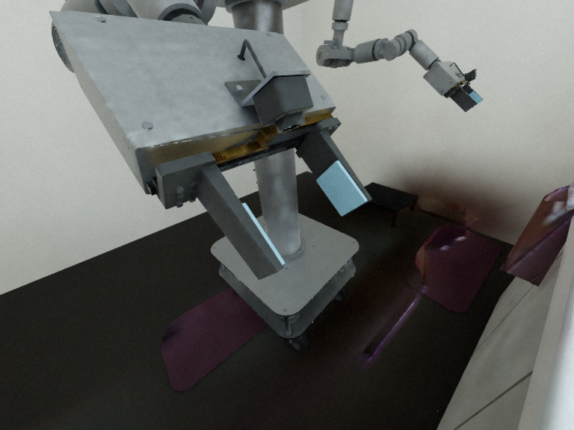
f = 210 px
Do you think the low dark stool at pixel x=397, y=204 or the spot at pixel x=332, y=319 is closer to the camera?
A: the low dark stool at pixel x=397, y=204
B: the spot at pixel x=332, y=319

B

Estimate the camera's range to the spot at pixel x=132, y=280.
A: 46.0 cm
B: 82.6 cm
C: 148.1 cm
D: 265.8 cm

C

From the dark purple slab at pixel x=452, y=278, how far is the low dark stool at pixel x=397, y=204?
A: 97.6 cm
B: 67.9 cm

B

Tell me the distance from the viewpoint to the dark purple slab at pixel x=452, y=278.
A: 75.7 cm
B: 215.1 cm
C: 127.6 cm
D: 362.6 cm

C

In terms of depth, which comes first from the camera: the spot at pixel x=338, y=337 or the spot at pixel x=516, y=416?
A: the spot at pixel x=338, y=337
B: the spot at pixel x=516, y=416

B

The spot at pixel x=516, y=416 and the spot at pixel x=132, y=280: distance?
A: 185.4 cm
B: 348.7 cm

A

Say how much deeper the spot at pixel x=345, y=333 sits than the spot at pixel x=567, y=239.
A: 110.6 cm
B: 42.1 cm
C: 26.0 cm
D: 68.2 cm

D

